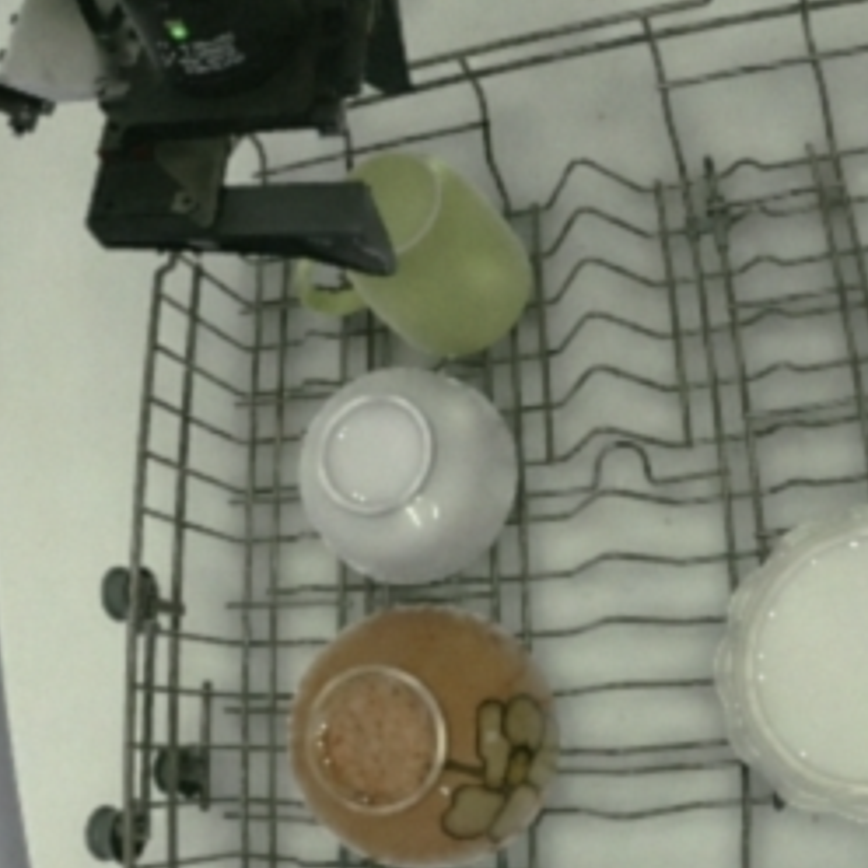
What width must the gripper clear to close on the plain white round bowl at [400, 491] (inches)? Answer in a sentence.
The breadth of the plain white round bowl at [400, 491] is about 4.2 in.

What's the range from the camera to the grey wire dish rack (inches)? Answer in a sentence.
The estimated depth of the grey wire dish rack from the camera is 15.2 in.

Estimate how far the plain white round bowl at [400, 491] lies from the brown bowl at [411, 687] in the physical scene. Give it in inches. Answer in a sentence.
The 3D distance between the brown bowl at [411, 687] and the plain white round bowl at [400, 491] comes to 3.7 in.

